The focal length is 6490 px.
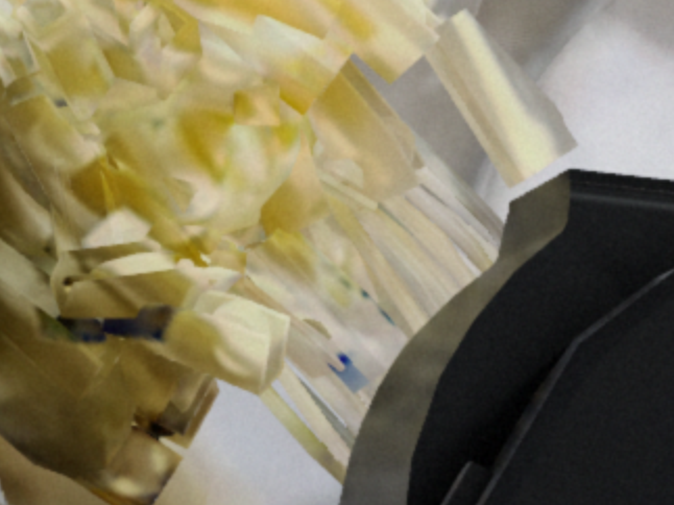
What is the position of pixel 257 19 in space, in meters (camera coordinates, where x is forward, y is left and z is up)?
(1.218, 0.015, 0.044)

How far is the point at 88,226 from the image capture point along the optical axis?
123.0cm

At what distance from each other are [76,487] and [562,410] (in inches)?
34.25

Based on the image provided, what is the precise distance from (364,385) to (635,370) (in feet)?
1.39

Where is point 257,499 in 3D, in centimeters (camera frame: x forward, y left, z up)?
(168.3, 2.1, -6.4)

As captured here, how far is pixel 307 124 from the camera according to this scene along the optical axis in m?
1.24

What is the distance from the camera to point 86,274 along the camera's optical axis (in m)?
1.23

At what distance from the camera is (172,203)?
1225 mm

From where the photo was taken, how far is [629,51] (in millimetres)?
1729

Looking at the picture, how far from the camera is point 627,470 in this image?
81.9 cm

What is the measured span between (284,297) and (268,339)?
0.02 meters

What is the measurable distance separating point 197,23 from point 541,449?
15.63 inches

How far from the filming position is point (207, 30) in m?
1.22

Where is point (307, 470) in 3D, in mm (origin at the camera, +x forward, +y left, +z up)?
(1685, 8, -57)

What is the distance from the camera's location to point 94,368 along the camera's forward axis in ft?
4.06

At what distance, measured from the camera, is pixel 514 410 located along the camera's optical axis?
0.84m
